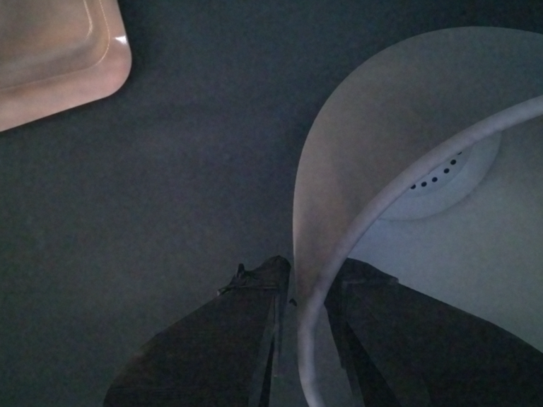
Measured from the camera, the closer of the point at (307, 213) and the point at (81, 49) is the point at (307, 213).
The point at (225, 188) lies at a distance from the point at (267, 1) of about 9.0 cm.
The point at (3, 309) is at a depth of 29.2 cm.
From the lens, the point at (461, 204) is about 23.8 cm away.
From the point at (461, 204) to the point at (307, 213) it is 12.0 cm.
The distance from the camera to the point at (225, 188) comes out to 27.0 cm.
